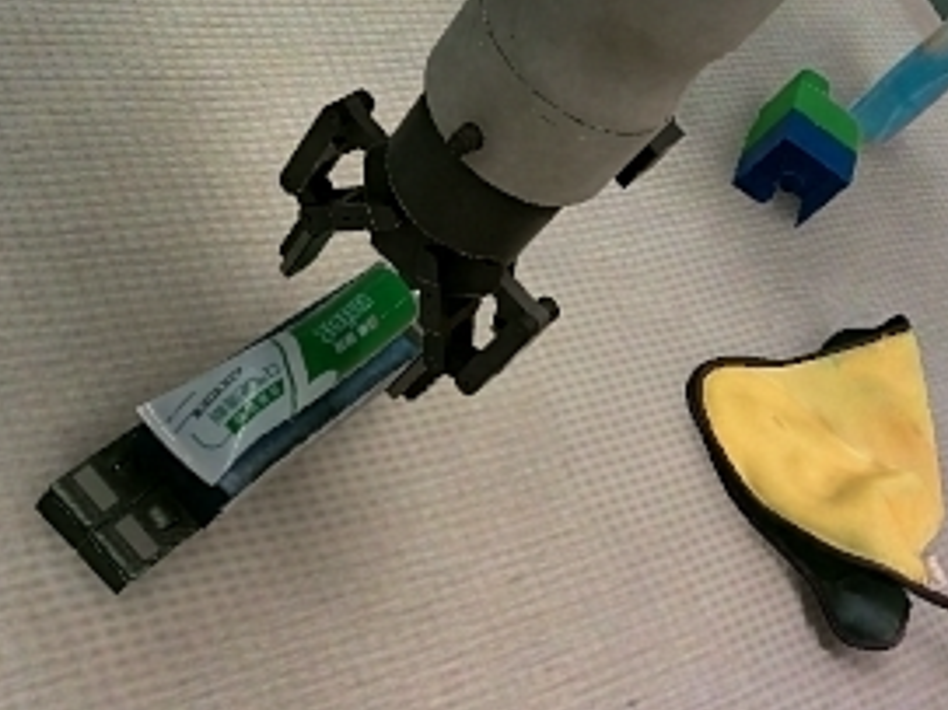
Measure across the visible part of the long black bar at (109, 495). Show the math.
Actual size ≈ 6.2 cm
Edges: (83, 461), (157, 559)
Size in pixels = sqrt((157 - 83)^2 + (559 - 461)^2) = 123 px
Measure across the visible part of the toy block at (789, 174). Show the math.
Actual size ≈ 7.3 cm
Edges: (762, 202), (832, 133)
Size in pixels = sqrt((832 - 762)^2 + (202 - 133)^2) = 98 px
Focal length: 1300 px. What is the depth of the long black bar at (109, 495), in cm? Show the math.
Depth = focal length * actual size / size in pixels = 1300 * 6.2 / 123 = 65.5 cm
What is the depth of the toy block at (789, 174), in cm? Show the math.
Depth = focal length * actual size / size in pixels = 1300 * 7.3 / 98 = 96.8 cm
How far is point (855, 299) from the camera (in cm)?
101.9
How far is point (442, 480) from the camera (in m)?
0.768
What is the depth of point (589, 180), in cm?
49.2
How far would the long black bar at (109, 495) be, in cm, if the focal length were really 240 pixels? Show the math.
Depth = focal length * actual size / size in pixels = 240 * 6.2 / 123 = 12.1 cm
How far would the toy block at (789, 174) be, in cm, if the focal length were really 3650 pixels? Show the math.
Depth = focal length * actual size / size in pixels = 3650 * 7.3 / 98 = 271.9 cm
